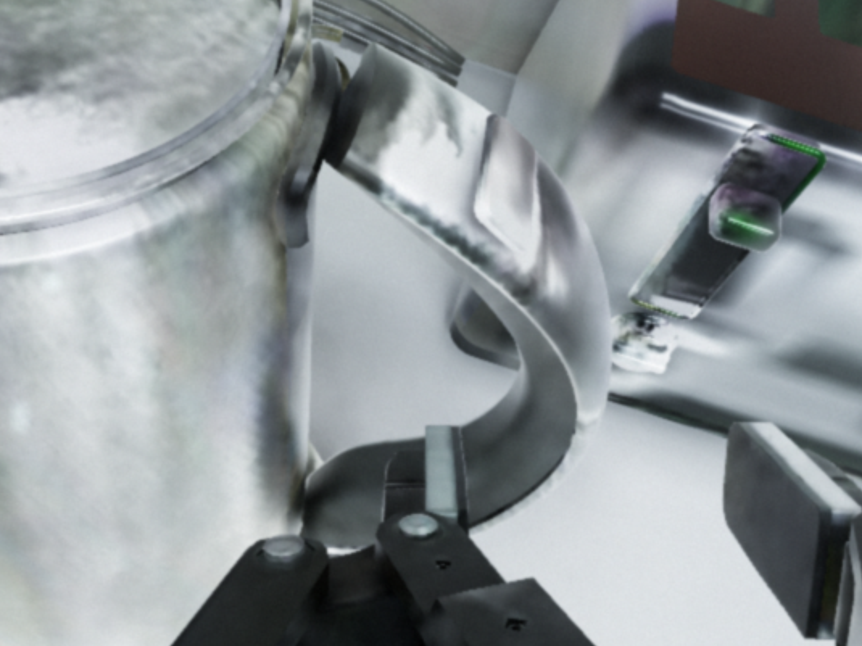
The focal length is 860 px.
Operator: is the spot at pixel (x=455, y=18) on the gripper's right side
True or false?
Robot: false
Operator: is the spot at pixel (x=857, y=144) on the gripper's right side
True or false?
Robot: true
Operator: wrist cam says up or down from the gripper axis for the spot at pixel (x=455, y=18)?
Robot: up
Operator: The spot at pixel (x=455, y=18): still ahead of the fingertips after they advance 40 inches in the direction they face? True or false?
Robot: false
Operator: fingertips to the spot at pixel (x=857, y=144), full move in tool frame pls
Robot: right by 4.3 inches; up by 2.0 inches; forward by 5.4 inches
